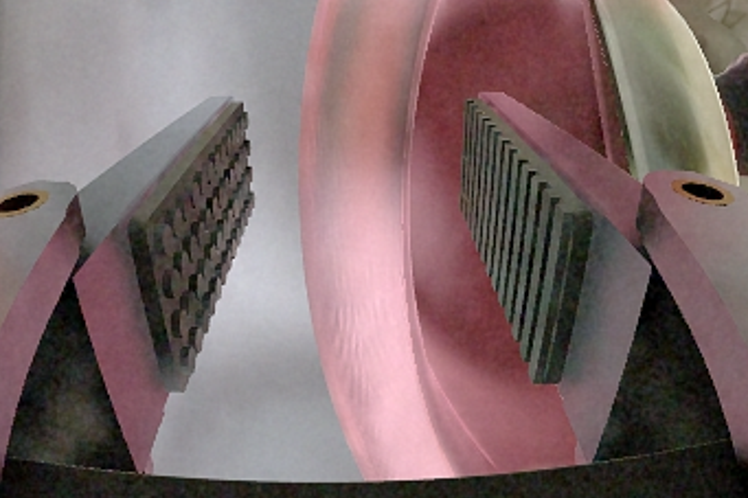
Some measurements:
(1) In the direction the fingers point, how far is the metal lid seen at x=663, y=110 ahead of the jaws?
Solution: Roughly 0.5 in ahead of the tips.
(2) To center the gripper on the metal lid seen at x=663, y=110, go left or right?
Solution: I'm going with right.
